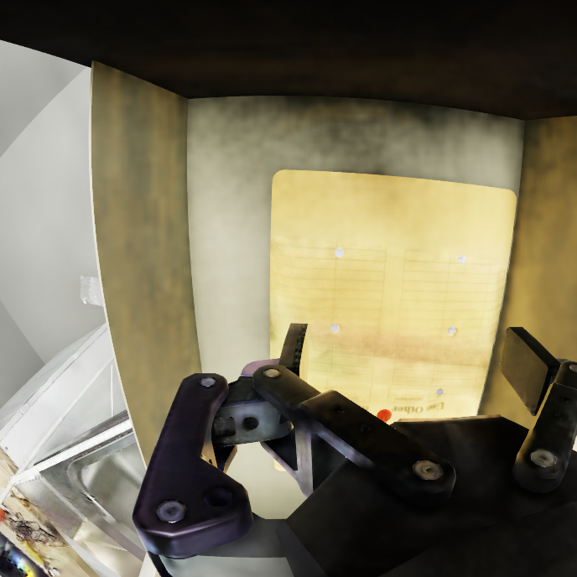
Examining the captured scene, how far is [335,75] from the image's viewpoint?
0.760ft

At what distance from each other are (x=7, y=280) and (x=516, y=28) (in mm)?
2016

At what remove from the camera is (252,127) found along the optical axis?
33.3 cm

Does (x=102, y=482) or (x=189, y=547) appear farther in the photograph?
(x=102, y=482)

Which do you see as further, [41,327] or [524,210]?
[41,327]

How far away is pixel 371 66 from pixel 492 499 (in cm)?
22.1

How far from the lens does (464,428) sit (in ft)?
0.28

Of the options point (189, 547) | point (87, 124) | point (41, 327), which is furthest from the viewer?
point (41, 327)

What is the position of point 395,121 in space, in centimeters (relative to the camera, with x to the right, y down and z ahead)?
(9.4, -15.4, 32.2)

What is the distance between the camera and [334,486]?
73 mm

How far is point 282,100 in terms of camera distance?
1.059ft

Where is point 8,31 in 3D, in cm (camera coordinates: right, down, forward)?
(-11.1, -9.6, 9.9)

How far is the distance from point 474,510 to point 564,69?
7.53 inches

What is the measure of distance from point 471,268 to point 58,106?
1619mm

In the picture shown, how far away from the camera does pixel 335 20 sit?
0.13 m

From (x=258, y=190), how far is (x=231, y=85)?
10.7 cm

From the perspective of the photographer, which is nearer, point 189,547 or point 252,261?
point 189,547

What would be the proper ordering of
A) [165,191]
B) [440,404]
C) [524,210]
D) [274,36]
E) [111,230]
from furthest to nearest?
[440,404]
[524,210]
[165,191]
[111,230]
[274,36]

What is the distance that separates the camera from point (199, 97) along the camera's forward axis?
0.32 meters

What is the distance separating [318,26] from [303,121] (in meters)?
0.20

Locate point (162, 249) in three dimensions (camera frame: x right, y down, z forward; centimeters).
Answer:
(-10.1, -3.1, 29.9)

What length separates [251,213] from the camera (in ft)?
1.18

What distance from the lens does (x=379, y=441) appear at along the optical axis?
76 mm
